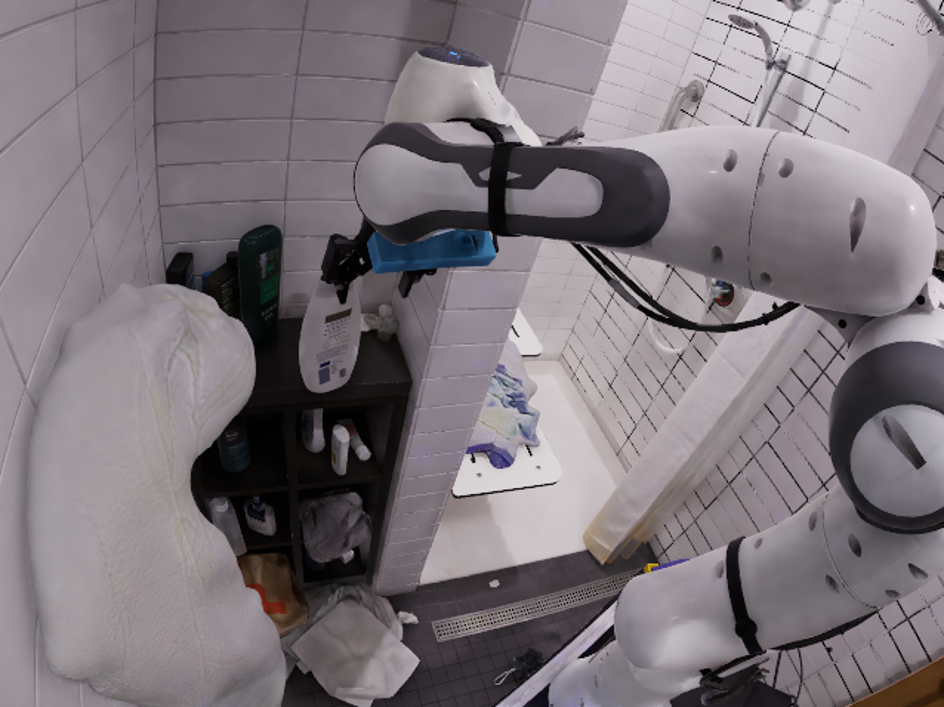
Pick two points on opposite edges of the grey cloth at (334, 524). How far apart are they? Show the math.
Physical size ≈ 17.3 cm
Edge pixels: (303, 534), (369, 514)
Size in the image = sqrt((369 - 303)^2 + (534 - 514)^2) = 69 px
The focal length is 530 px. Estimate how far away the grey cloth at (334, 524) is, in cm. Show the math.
Distance = focal length * physical size / size in the image = 530 * 17.3 / 69 = 132.9 cm
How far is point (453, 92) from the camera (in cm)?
39.9
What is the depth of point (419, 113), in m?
0.417
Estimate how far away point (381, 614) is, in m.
1.498
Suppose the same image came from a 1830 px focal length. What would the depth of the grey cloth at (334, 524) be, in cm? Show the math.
Distance = focal length * physical size / size in the image = 1830 * 17.3 / 69 = 458.8 cm
